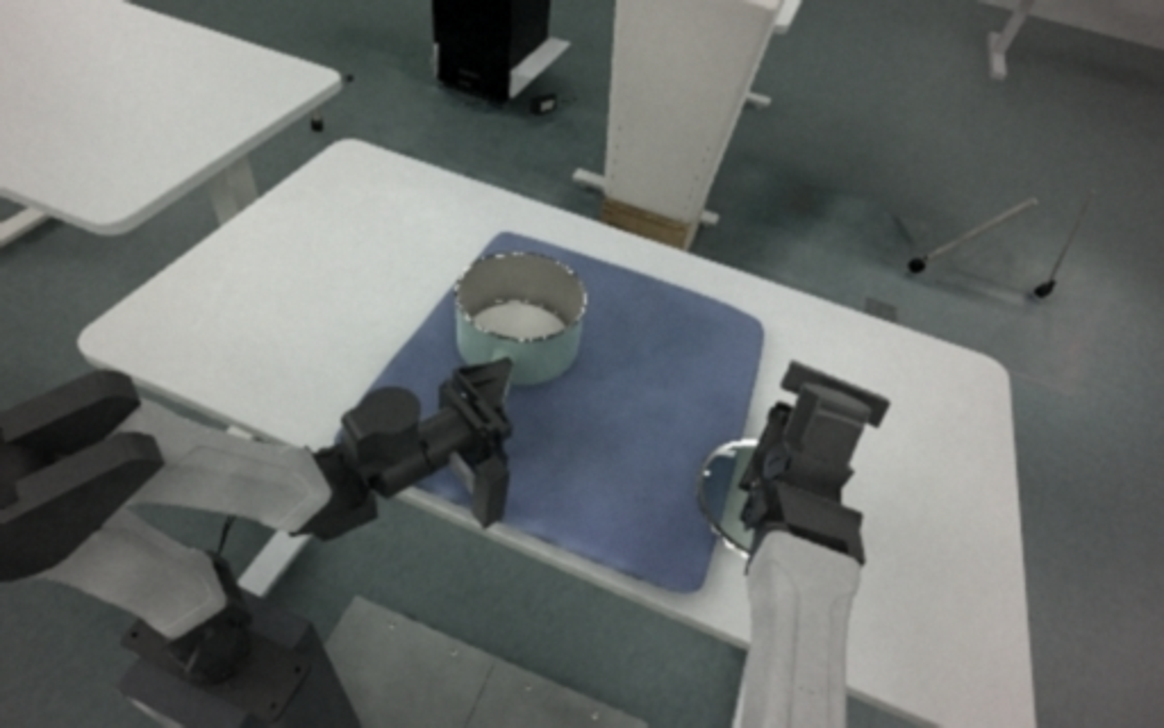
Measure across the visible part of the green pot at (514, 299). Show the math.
Actual size ≈ 15.6 cm
Edges: (457, 324), (581, 324)
Size in the image = 581 - 457 = 124 px
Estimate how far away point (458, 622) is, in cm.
141.3
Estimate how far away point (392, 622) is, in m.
1.314
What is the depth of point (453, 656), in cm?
128.6
